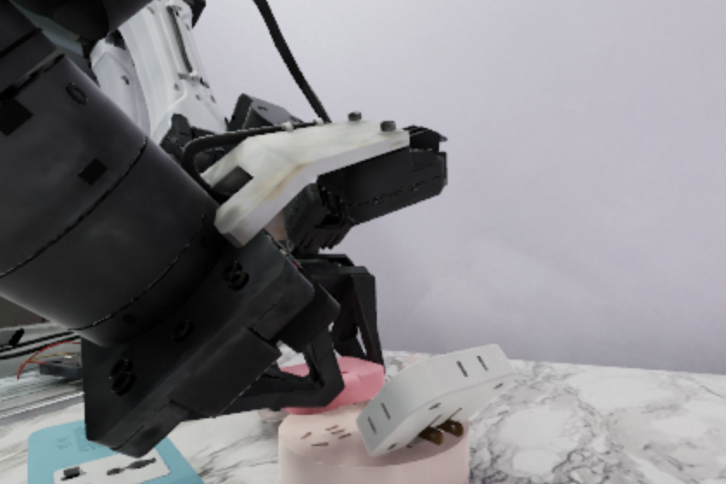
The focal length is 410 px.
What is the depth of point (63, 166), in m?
0.09
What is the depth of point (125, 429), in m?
0.10
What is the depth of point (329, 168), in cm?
12.9
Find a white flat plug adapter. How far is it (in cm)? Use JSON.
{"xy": [424, 391], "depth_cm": 14.9}
